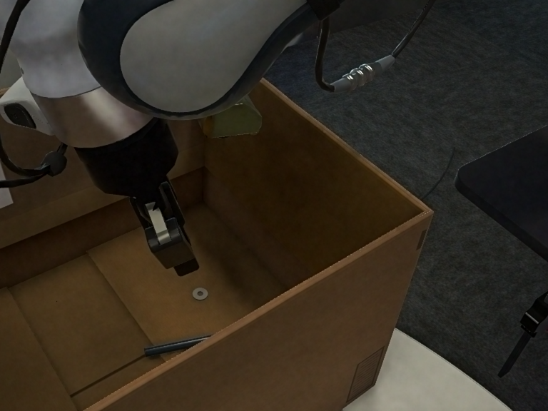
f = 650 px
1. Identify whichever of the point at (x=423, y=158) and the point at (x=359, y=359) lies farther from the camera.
The point at (x=423, y=158) is further away.
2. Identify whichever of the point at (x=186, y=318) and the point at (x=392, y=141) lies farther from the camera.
The point at (x=392, y=141) is further away.
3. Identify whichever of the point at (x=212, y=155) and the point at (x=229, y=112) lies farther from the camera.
The point at (x=212, y=155) is further away.
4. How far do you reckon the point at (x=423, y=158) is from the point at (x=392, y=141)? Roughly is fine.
About 13 cm apart.
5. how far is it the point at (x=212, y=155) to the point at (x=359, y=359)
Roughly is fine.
That's roughly 31 cm.
